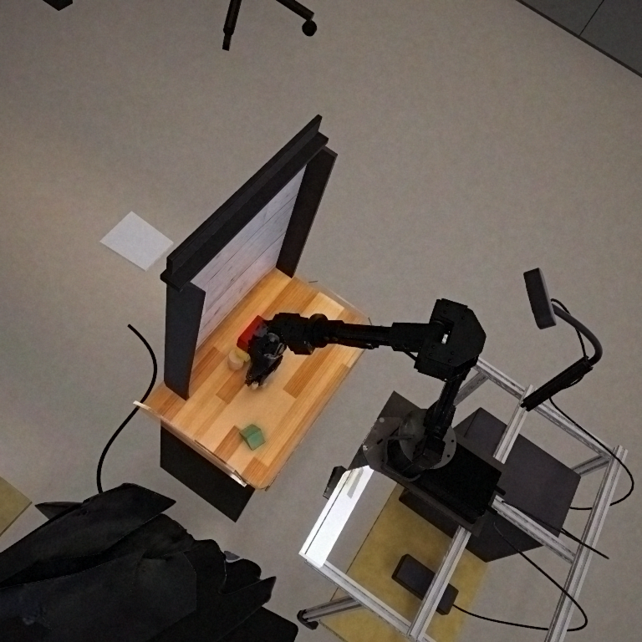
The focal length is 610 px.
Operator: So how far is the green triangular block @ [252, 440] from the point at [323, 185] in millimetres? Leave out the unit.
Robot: 447
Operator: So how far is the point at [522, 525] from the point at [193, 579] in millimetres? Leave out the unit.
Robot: 594
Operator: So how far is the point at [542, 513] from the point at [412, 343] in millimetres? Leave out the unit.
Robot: 622
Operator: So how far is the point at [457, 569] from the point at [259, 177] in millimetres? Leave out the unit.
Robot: 1042
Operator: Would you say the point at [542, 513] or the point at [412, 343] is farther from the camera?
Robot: point at [542, 513]
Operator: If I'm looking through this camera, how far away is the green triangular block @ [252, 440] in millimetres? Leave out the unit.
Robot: 1051
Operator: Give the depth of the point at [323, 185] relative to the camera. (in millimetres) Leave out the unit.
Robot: 1002
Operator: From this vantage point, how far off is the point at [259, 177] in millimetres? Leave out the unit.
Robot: 832
